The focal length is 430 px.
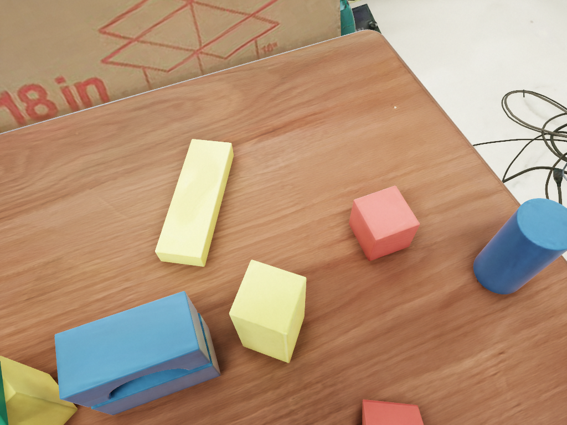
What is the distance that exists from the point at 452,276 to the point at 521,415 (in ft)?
0.262

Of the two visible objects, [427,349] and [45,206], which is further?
[45,206]

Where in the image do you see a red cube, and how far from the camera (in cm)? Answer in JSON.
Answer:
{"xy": [381, 215], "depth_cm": 25.2}

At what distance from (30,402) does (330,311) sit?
156 millimetres

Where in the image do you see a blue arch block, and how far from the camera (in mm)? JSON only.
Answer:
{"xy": [83, 375], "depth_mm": 182}

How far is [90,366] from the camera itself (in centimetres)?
18.4

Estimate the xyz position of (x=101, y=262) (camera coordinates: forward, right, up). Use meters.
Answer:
(0.273, -0.116, -0.032)

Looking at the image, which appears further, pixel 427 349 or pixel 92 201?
pixel 92 201

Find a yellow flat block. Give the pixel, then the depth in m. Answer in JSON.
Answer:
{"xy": [195, 238], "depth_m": 0.264}

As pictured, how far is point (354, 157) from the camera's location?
1.022 feet

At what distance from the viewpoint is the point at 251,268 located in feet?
0.668

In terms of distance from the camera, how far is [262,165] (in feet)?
1.018

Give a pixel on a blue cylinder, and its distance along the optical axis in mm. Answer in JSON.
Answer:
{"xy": [537, 247], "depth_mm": 206}

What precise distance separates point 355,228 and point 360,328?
6.2 centimetres

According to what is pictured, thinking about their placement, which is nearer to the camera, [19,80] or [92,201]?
[92,201]

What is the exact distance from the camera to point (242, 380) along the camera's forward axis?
0.771 feet

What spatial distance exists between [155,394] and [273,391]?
6.2 centimetres

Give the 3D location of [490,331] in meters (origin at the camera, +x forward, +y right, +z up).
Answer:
(0.246, 0.118, -0.068)

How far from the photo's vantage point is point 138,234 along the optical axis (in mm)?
283

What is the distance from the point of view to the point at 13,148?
32.4 cm

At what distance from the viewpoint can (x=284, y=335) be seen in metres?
0.189
